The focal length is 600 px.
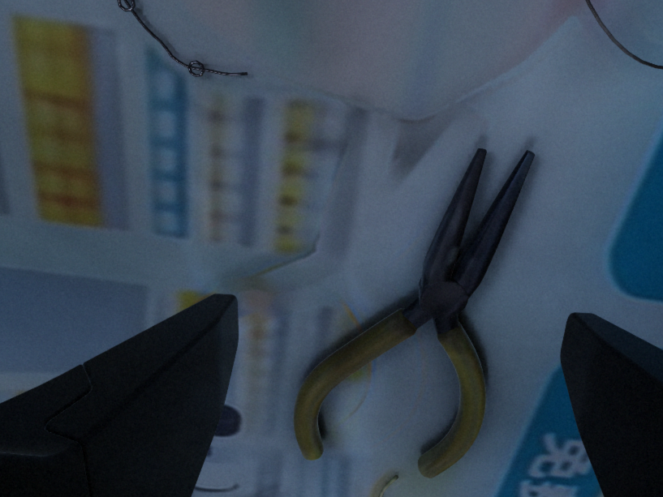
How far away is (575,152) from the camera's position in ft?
0.51

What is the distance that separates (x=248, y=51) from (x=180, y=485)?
99 millimetres

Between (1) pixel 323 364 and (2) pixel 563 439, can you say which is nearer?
(1) pixel 323 364

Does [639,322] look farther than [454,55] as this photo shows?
Yes

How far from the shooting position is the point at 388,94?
14.9 cm

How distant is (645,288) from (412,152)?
0.09m

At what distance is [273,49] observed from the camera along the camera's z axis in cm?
14.4

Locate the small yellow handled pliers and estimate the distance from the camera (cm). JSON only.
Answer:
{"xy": [444, 284], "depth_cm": 17.1}

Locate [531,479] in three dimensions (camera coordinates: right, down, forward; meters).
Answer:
(0.078, 0.090, 0.233)

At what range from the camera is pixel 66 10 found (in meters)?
0.14

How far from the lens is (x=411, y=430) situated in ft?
0.72

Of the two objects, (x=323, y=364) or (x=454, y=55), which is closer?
(x=454, y=55)

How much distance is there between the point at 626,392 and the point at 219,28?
115 millimetres

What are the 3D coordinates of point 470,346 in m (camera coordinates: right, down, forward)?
(0.043, 0.030, 0.186)

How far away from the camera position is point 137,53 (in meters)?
0.15

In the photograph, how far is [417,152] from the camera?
157mm

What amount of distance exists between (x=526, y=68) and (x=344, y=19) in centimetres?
4.5

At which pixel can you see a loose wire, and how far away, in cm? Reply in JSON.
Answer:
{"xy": [644, 63], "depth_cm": 14.0}

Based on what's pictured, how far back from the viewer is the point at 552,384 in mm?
204
